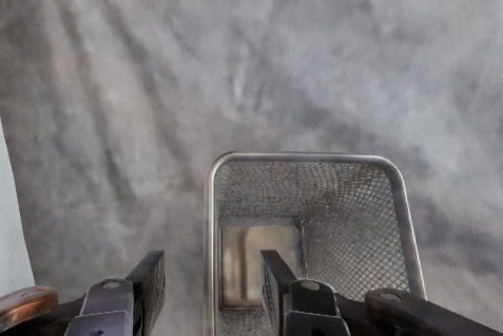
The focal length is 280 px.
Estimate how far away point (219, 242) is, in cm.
22.2
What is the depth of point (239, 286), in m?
0.21
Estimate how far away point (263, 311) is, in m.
0.21
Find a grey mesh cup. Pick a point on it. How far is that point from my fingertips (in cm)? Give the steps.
Where the fingertips would meet: pixel (213, 271), depth ≈ 12.8 cm
Grey mesh cup: pixel (228, 254), depth ≈ 22.0 cm
Ahead = object depth - fingertip depth = 22.0 - 12.8 = 9.2 cm
Right of the fingertips ≈ 1.0 cm
Down from the fingertips ≈ 1.6 cm
Total distance = sqrt(ahead^2 + right^2 + down^2) = sqrt(9.2^2 + 1.0^2 + 1.6^2) = 9.4 cm
